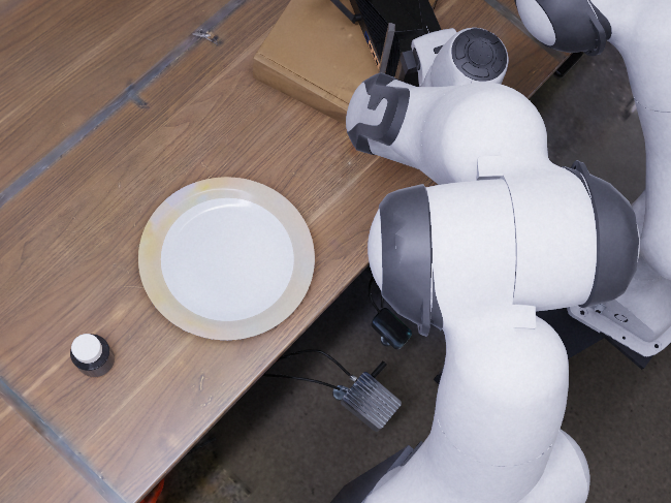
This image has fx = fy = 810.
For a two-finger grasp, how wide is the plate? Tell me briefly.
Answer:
In reality, the plate is 26.2 cm wide.
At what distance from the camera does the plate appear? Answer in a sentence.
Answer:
The distance from the camera to the plate is 123.1 cm.
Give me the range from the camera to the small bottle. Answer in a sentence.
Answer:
The photo places the small bottle at a depth of 112.5 cm.
